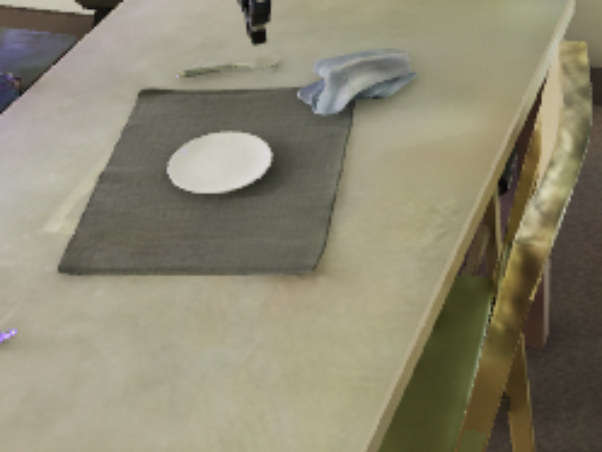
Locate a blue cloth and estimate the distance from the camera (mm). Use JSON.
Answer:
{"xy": [385, 73], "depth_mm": 1694}

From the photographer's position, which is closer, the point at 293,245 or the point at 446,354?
the point at 293,245

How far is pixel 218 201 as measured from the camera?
1527 mm

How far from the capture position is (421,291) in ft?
4.42

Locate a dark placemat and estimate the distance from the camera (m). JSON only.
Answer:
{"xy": [134, 213], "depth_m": 1.528}

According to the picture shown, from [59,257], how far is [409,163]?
47.3 cm

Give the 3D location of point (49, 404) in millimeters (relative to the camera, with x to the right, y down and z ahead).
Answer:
(-271, 194, 1277)

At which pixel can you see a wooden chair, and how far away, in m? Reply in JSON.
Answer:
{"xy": [441, 387], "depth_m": 1.636}

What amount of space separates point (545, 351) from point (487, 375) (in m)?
0.95

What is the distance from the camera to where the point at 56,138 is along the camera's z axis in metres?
1.70

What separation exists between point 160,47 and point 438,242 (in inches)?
27.15

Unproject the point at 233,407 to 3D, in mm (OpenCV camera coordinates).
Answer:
(-71, 193, 1240)

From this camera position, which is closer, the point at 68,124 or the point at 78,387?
the point at 78,387

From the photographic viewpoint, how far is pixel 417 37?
1.82 metres

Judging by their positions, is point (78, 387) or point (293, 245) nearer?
point (78, 387)

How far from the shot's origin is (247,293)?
138.1 centimetres

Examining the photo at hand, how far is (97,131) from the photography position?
1702mm

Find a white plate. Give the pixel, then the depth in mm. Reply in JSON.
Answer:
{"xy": [228, 155], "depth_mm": 1592}

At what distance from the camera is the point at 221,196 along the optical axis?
5.036 ft

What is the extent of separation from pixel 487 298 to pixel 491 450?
1.501ft

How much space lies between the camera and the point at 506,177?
2.67m
